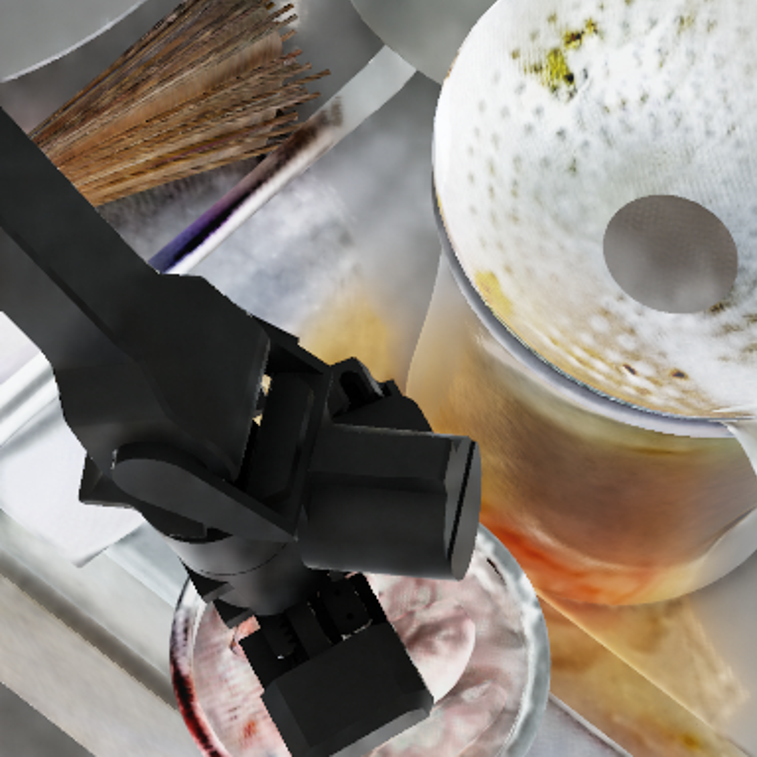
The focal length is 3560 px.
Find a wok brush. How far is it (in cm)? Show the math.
Position in the image: (148, 97)
Edge pixels: (147, 30), (257, 155)
Size in pixels = √((257 - 147)² + (155 - 30)²) = 167 px
Physical size ≈ 8.3 cm
Depth = focal length · physical size / size in pixels = 3560 · 8.3 / 167 = 176.9 cm
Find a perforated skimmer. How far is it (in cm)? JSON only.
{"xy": [545, 140], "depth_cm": 161.8}
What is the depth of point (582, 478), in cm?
162.5
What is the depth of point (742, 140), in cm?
164.9
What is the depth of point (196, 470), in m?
1.316
